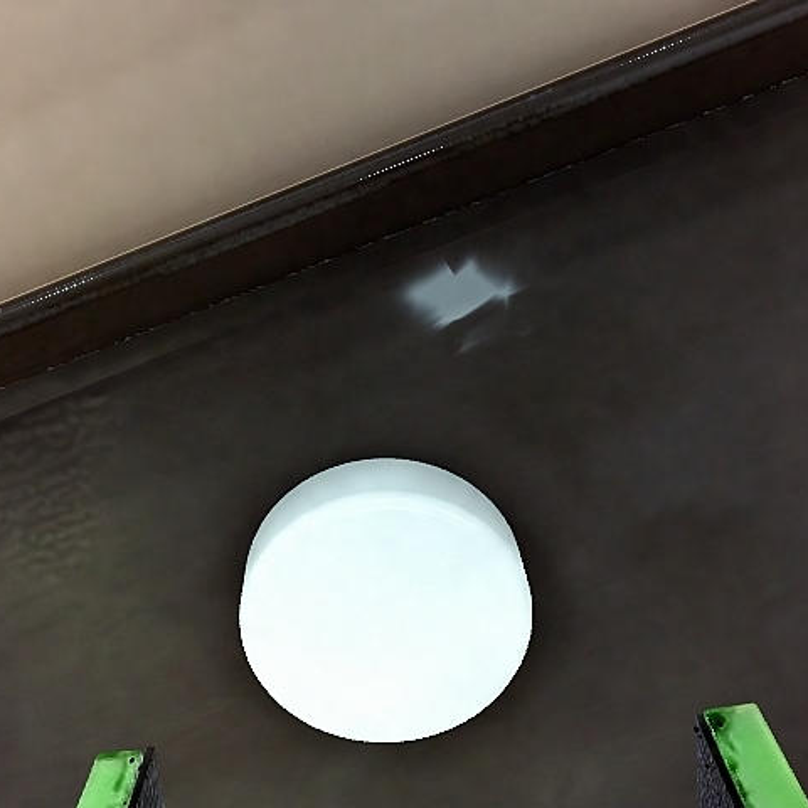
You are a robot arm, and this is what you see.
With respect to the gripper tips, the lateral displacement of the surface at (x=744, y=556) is 63 millimetres to the right.
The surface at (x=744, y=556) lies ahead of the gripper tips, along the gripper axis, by 46 millimetres.
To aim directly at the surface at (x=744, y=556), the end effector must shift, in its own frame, up.
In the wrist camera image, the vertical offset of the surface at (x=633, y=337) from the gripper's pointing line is 54 millimetres up.
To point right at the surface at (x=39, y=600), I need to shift 73 millimetres to the left and 1 millimetre up.
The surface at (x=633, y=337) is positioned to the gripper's right.
